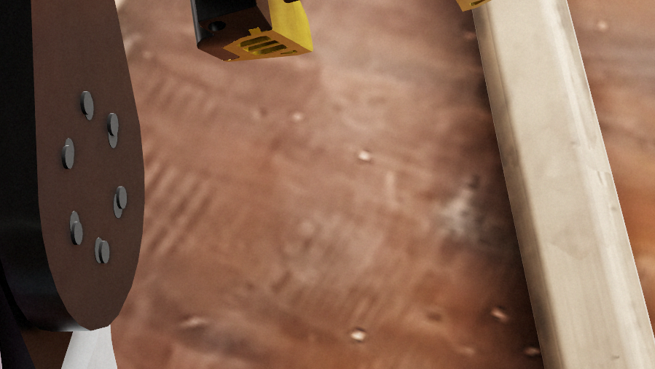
Prompt: Which one is more in the foreground, the surface at (26, 179) or the surface at (640, 292)?
Response: the surface at (26, 179)

Prompt: I'd like the distance from the camera to the surface at (376, 144). Report lengths in inches.
Response: about 42.0 inches

Prompt: Depth reading at the surface at (503, 120), in inches?
Response: about 40.6 inches

Prompt: I need the actual distance from the surface at (26, 179) to the surface at (503, 120), not the on-screen one. Report lengths in inches.
Response: about 18.0 inches

Prompt: Estimate the distance from the camera to the surface at (266, 287). Report lengths in inches.
Response: about 41.3 inches

Prompt: Is the surface at (616, 87) less than 18 inches away from where the picture was taken? Return a boolean.
Response: false

